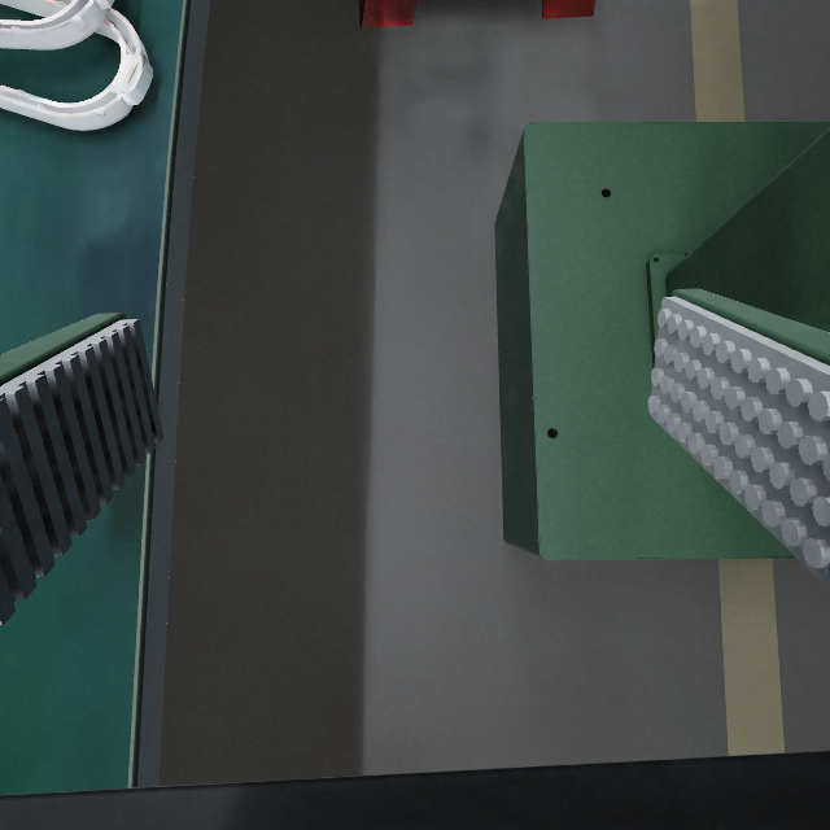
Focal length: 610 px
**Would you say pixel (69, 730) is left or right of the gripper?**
Left

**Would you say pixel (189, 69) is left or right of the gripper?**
Left

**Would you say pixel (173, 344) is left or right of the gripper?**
Left

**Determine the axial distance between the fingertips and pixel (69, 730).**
8.5 cm

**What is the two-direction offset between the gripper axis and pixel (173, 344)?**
Left 11.5 cm, then down 5.0 cm

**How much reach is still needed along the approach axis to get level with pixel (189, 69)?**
25.9 cm

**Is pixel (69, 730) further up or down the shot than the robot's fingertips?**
Down

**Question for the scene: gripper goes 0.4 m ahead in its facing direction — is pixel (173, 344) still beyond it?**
Nope

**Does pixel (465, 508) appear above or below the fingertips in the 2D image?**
Below

